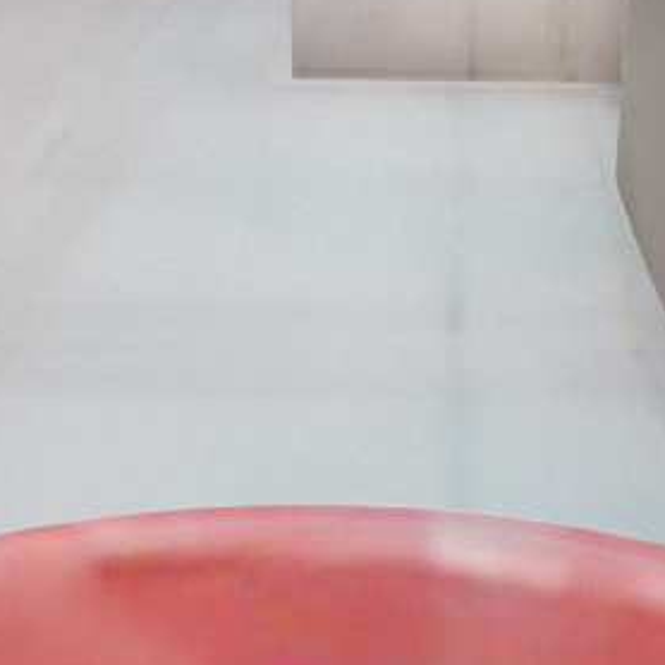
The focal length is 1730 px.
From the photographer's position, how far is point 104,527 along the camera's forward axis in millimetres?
285

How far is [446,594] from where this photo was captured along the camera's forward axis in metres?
0.283

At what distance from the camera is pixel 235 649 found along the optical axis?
0.288 m

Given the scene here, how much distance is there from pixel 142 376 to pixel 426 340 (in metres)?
0.156

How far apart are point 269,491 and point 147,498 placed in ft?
0.177

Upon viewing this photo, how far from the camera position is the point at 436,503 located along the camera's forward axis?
29.86 inches

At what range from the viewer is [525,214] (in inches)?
44.84

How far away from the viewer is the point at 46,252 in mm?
1079

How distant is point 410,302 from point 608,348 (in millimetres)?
126

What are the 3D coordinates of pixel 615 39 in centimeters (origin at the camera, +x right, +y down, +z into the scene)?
(23.9, -24.7, 145.7)

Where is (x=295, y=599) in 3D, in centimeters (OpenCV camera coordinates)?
(-0.6, 4.4, 28.6)

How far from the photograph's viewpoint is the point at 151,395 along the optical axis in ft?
2.861

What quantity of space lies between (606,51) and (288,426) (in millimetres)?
732

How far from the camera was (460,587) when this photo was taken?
0.282 meters

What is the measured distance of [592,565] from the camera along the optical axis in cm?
27.5

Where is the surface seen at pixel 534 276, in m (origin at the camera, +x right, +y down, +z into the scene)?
(0.121, -0.034, 1.028)
